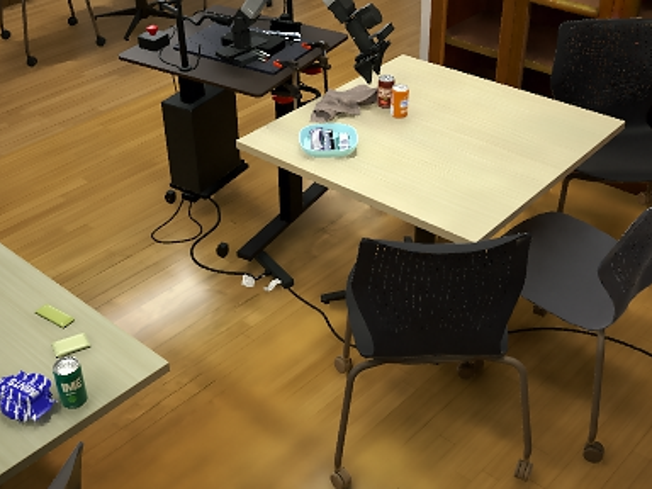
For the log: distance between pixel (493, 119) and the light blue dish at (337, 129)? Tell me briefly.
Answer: Best guess: 1.7 ft.
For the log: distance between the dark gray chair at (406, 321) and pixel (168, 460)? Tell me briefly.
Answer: Best guess: 2.9 ft.
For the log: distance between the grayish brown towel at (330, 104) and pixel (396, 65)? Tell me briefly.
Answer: Best guess: 1.5 ft.
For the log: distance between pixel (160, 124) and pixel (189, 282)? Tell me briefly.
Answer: Best guess: 4.6 ft.
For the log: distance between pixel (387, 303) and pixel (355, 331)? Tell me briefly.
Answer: Best guess: 0.8 ft.
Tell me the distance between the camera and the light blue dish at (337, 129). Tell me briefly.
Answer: Somewhere near 9.2 ft.
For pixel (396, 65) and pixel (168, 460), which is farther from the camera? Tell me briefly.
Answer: The more distant is pixel (396, 65).
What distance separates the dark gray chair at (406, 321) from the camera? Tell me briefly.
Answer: Estimated at 7.4 ft.
